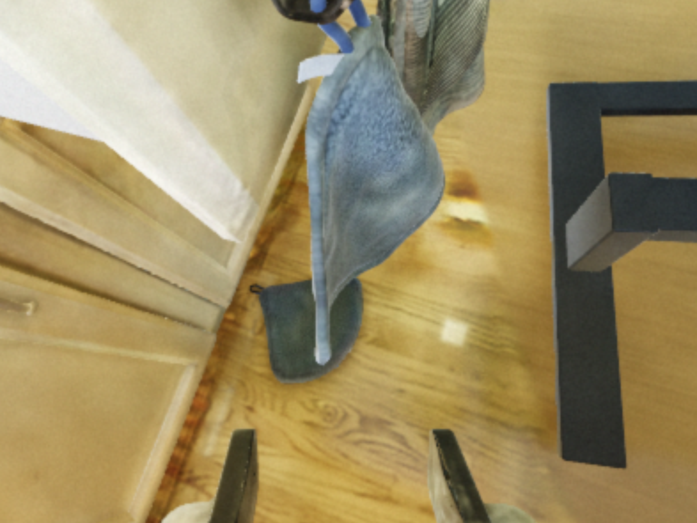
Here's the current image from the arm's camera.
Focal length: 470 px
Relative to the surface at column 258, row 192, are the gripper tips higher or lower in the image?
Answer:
In the image, the gripper tips appear lower than the surface at column 258, row 192.
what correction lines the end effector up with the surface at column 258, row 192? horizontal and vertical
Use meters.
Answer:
The lateral and vertical move bringing the gripper in line with the surface at column 258, row 192 is 0.033 m left and 0.072 m up.
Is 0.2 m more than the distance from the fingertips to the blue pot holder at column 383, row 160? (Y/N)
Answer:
Y
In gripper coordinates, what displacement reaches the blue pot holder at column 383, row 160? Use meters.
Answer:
Using the gripper's own axes, the move from the fingertips to the blue pot holder at column 383, row 160 is 0.026 m right, 0.081 m up and 0.113 m forward.
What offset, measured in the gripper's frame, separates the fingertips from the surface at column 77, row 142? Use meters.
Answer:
Relative to the jaws and in their own frame, the surface at column 77, row 142 is 0.236 m left, 0.082 m up and 0.317 m forward.
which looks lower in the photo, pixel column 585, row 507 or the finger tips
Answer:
In the photo, pixel column 585, row 507 appears lower than the finger tips.
